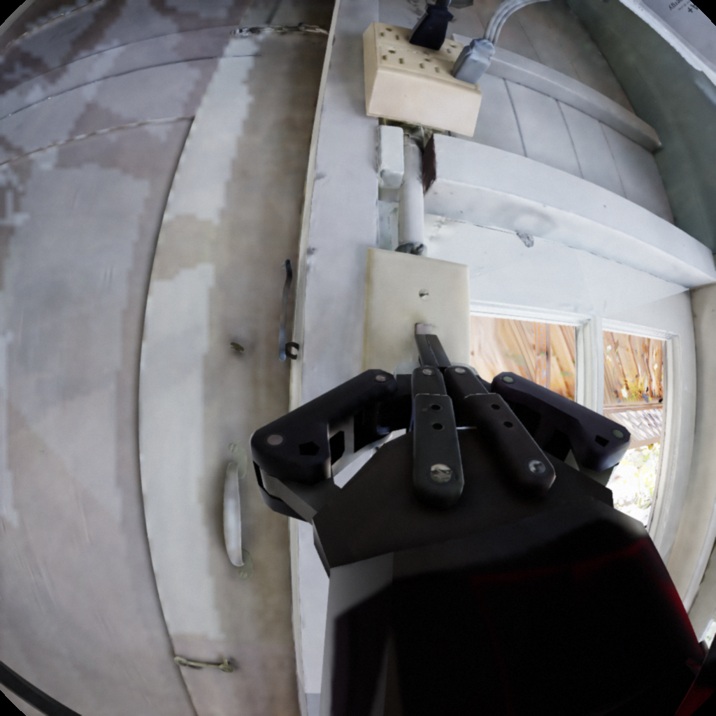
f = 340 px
Need the left-right offset of the metal hook @ (283, 311) wrt the fingertips. (Unit: cm) Count left as positive.

7.9

Determine the vertical component, in the gripper camera image, of the black power plug @ (434, 26)'s offset from the gripper's pointing line. (Unit: cm) Use signs: + is down.

-22.4

In this wrist-cam shot, is the surface at (598, 385) right of the fingers?

yes

Estimate how much forward motion is left before the fingertips draw even with the surface at (598, 385). (Unit: cm)

7.2

How should I move — left/right, up/down — so the gripper aims at the surface at (577, 354)? (Unit: cm) Count left and down as positive.

(-18.4, 5.2)

distance left right from fingers to the black power plug @ (434, 26)? (Unit: cm) Use signs: + is left.

-2.2

Per the end effector's camera, does it need to go up or down to point at the surface at (598, 385)?

down

